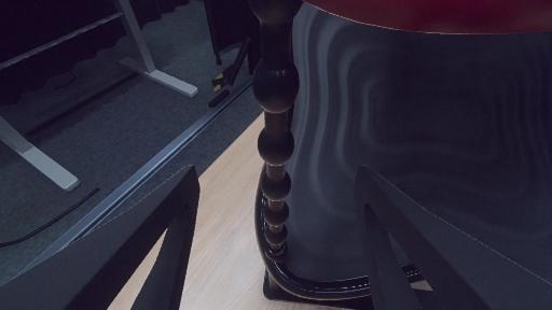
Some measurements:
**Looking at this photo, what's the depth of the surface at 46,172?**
1.19m

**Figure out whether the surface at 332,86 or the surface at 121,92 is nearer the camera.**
The surface at 332,86

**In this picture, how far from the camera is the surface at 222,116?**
1.47m

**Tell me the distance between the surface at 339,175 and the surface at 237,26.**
1.82m

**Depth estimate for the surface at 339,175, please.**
0.23m

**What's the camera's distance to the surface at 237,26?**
1.80m

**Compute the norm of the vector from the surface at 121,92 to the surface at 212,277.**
1.65m

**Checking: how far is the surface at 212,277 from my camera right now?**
0.30m

